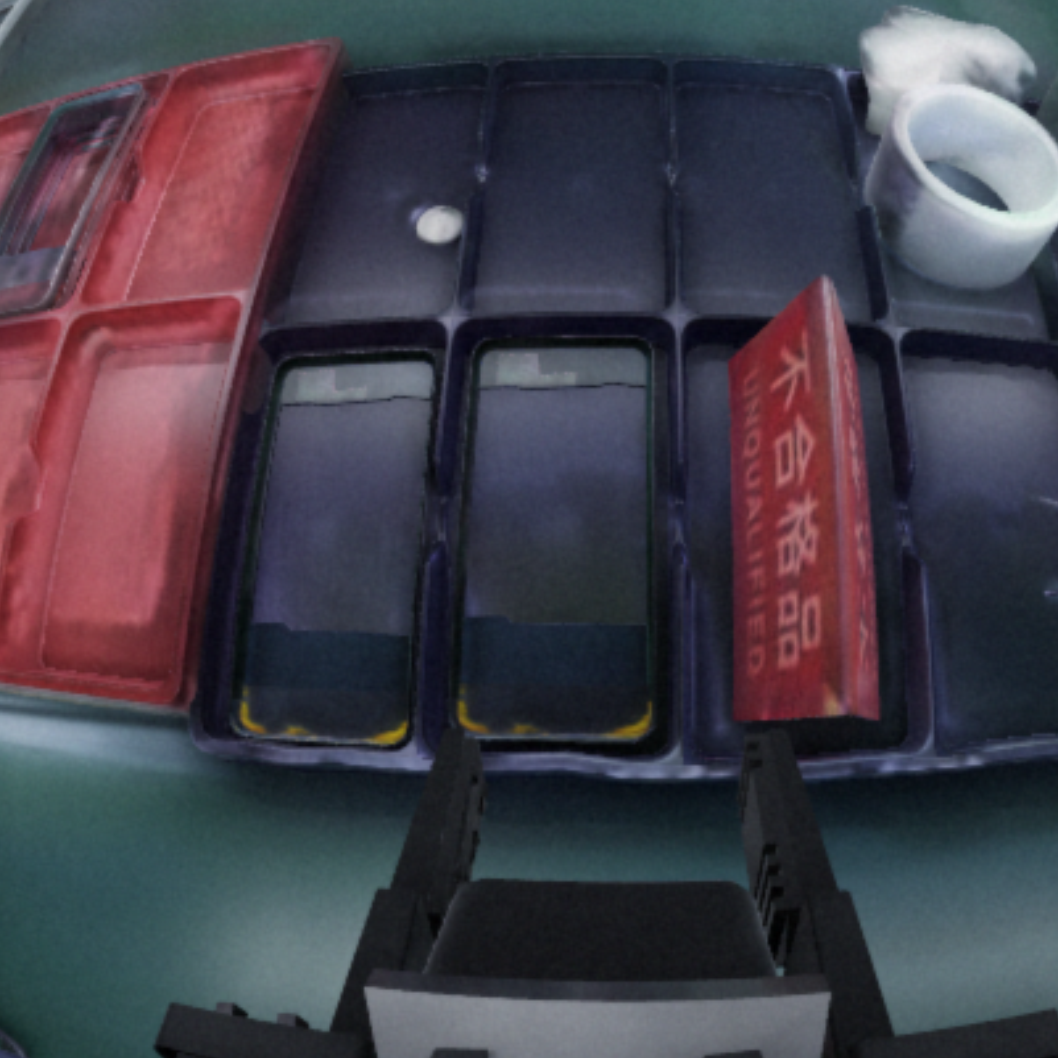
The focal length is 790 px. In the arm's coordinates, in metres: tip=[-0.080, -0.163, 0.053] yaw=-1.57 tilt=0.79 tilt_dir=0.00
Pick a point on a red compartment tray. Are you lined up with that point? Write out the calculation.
Red compartment tray: at (25, 455)
Where the gripper would land if lowered vertically: (619, 769)
Offset right in the picture ~ -0.306 m
Offset up in the picture ~ 0.136 m
Picture right, in the arm's axes = (cos(yaw), sin(yaw)) = (cos(-1.57), sin(-1.57)) = (0.001, -1.000)
Picture up, in the arm's axes = (-sin(yaw), cos(yaw)) = (1.000, 0.001)
Move = offset right * picture right + offset up * picture up = -0.306 * (0.001, -1.000) + 0.136 * (1.000, 0.001) = (0.136, 0.306) m
Target = tip + move = (-0.080, -0.163) + (0.136, 0.306) = (0.056, 0.143) m
Length of the move = sqrt(0.136**2 + 0.306**2) = 0.335 m
Lined up (within 0.02 m)? 0.335 >= 0.02, so no
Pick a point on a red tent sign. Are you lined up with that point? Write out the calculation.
Red tent sign: at (806, 579)
Where the gripper would land if lowered vertically: (619, 769)
Offset right in the picture ~ 0.061 m
Offset up in the picture ~ 0.060 m
Picture right, in the arm's axes = (cos(yaw), sin(yaw)) = (cos(-1.57), sin(-1.57)) = (0.001, -1.000)
Picture up, in the arm's axes = (-sin(yaw), cos(yaw)) = (1.000, 0.001)
Move = offset right * picture right + offset up * picture up = 0.061 * (0.001, -1.000) + 0.060 * (1.000, 0.001) = (0.060, -0.061) m
Target = tip + move = (-0.080, -0.163) + (0.060, -0.061) = (-0.020, -0.224) m
Length of the move = sqrt(0.060**2 + (-0.061)**2) = 0.086 m
Lined up (within 0.02 m)? 0.086 >= 0.02, so no
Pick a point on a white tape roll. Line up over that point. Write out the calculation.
White tape roll: at (964, 257)
Where the gripper would land if lowered vertically: (619, 769)
Offset right in the picture ~ 0.156 m
Offset up in the picture ~ 0.217 m
Picture right, in the arm's axes = (cos(yaw), sin(yaw)) = (cos(-1.57), sin(-1.57)) = (0.001, -1.000)
Picture up, in the arm's axes = (-sin(yaw), cos(yaw)) = (1.000, 0.001)
Move = offset right * picture right + offset up * picture up = 0.156 * (0.001, -1.000) + 0.217 * (1.000, 0.001) = (0.217, -0.156) m
Target = tip + move = (-0.080, -0.163) + (0.217, -0.156) = (0.137, -0.319) m
Length of the move = sqrt(0.217**2 + (-0.156)**2) = 0.267 m
Lined up already (within 0.02 m)? 0.267 >= 0.02, so no
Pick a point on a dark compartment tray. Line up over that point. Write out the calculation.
Dark compartment tray: at (1040, 521)
Where the gripper would land if lowered vertically: (619, 769)
Offset right in the picture ~ 0.184 m
Offset up in the picture ~ 0.098 m
Picture right, in the arm's axes = (cos(yaw), sin(yaw)) = (cos(-1.57), sin(-1.57)) = (0.001, -1.000)
Picture up, in the arm's axes = (-sin(yaw), cos(yaw)) = (1.000, 0.001)
Move = offset right * picture right + offset up * picture up = 0.184 * (0.001, -1.000) + 0.098 * (1.000, 0.001) = (0.098, -0.184) m
Target = tip + move = (-0.080, -0.163) + (0.098, -0.184) = (0.018, -0.347) m
Length of the move = sqrt(0.098**2 + (-0.184)**2) = 0.208 m
Lined up already (within 0.02 m)? 0.208 >= 0.02, so no
